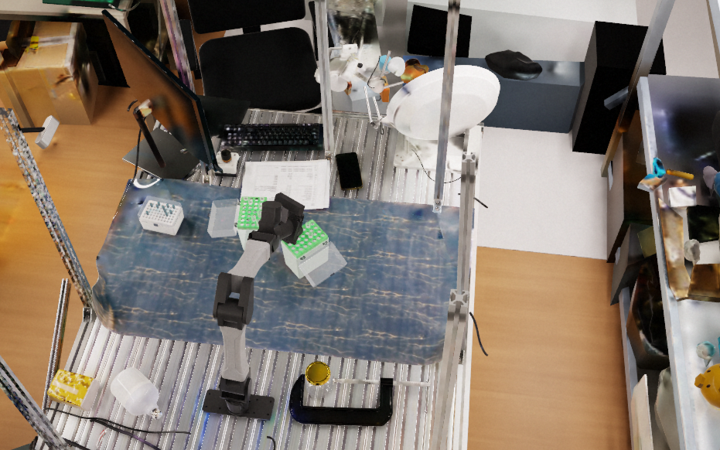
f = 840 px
The estimated distance from the black keyboard at [231, 134] to the pipette tip holder at [315, 268] is 0.69 m.
The distance from the camera to the pipette tip holder at [315, 268] is 2.60 m.
As far as I can tell, the black keyboard at [231, 134] is 3.00 m from the camera.
The distance from the black phone at [353, 175] to the white small tip box at [155, 215] is 0.68 m.
The z-distance from the camera to the point at [707, 275] is 2.76 m.
The distance between the lens and the yellow package at [76, 396] is 2.38 m.
Along the camera's viewing axis, the black phone at [353, 175] is 2.90 m out.
